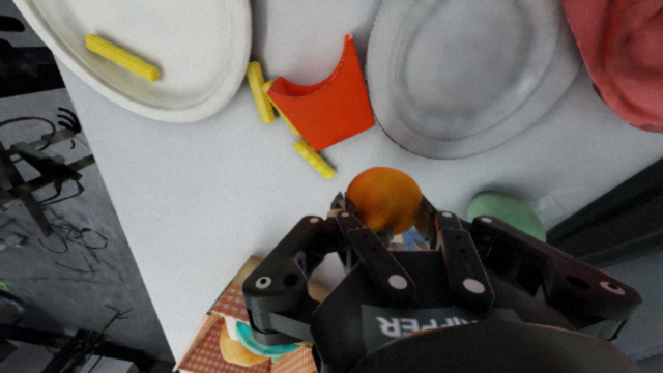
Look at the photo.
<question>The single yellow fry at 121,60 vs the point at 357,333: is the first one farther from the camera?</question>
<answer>yes</answer>
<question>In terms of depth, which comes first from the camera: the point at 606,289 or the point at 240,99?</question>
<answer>The point at 606,289 is closer.</answer>
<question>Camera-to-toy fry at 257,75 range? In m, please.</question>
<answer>Maybe 0.181m.</answer>
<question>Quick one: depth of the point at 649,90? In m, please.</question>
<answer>Close to 0.129m.</answer>
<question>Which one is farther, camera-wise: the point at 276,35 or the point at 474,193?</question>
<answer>The point at 474,193 is deeper.</answer>
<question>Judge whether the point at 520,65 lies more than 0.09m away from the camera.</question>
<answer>yes</answer>
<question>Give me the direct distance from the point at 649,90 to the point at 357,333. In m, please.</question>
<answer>I get 0.222m.</answer>
